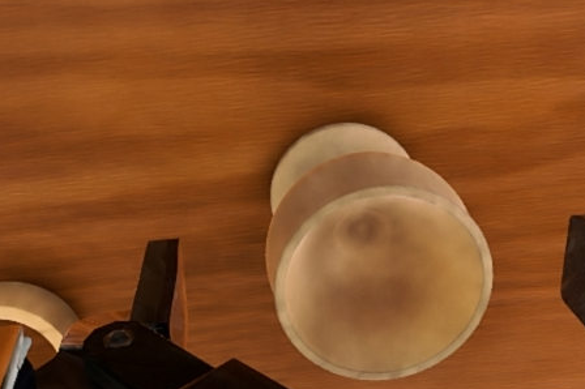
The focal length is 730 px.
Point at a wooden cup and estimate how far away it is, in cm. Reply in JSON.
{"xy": [374, 298], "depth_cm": 17.6}
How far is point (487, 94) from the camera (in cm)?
19.8
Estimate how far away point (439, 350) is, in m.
0.16
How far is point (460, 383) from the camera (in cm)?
23.3
